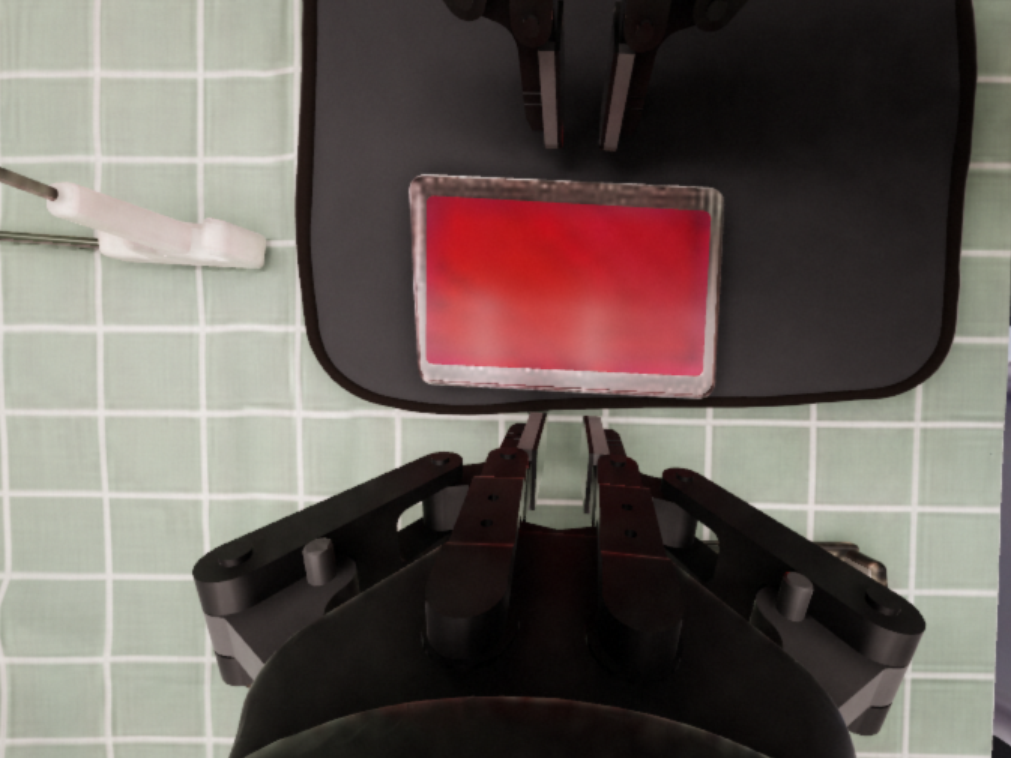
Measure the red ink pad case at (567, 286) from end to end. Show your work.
True size ≈ 12.7 cm
Opposite edges: (413, 280), (719, 293)
Size in the image = √((719 - 413)² + (293 - 280)²) = 306 px
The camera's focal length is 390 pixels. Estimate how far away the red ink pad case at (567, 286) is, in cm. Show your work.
Distance = focal length × true size / size in the image = 390 × 12.7 / 306 = 16.2 cm
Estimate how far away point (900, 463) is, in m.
0.176
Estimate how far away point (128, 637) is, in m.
0.182
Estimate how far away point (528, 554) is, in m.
0.077
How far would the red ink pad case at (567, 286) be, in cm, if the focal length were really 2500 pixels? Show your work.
Distance = focal length × true size / size in the image = 2500 × 12.7 / 306 = 103.8 cm
